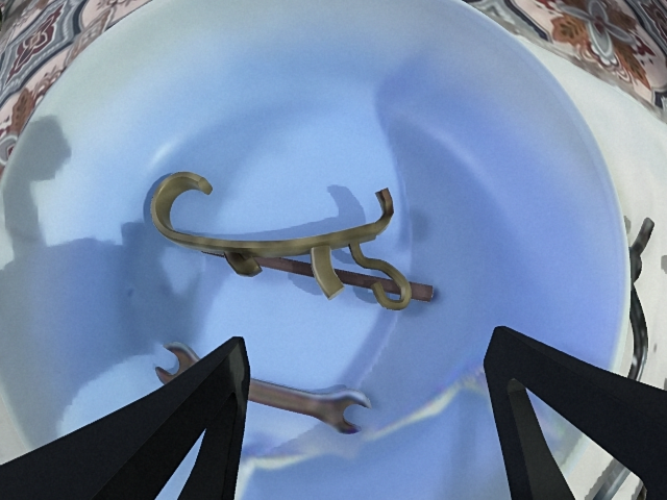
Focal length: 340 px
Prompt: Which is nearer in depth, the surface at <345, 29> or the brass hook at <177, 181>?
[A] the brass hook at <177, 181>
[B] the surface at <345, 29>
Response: [B] the surface at <345, 29>

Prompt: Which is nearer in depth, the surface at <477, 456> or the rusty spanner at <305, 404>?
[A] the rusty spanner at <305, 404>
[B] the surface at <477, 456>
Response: [B] the surface at <477, 456>

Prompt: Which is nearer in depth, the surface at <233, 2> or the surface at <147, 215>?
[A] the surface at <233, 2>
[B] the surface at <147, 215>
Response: [A] the surface at <233, 2>

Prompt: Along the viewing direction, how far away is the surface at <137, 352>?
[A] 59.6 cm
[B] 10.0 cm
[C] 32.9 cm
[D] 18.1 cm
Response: [D] 18.1 cm

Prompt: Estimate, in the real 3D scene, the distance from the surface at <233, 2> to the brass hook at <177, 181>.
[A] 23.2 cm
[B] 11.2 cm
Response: [B] 11.2 cm

